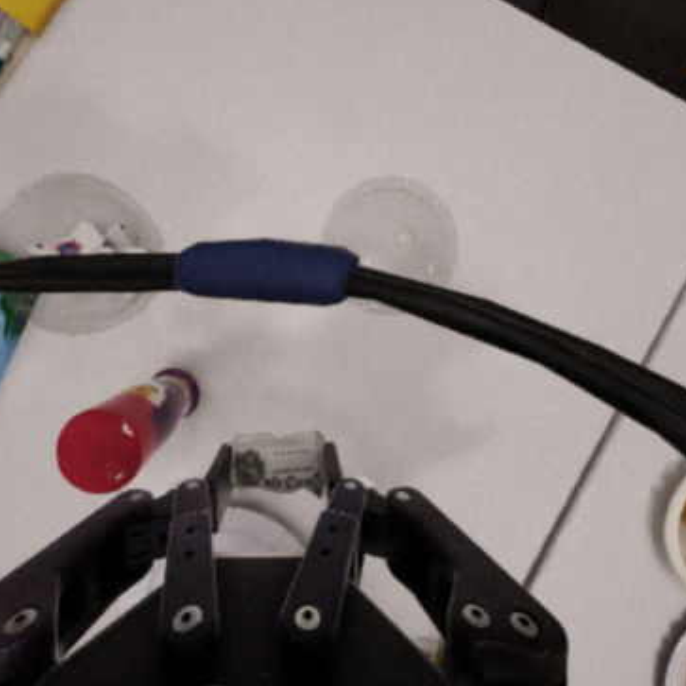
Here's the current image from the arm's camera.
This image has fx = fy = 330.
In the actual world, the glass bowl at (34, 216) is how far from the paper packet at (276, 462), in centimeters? 27.4 cm
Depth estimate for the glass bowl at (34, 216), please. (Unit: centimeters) 22.2 cm
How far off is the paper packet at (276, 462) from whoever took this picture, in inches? 6.4 in
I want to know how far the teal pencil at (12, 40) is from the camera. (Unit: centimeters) 22.1 cm
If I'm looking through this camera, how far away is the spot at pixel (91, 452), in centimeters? 17.6 cm
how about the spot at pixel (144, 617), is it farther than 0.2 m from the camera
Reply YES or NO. NO
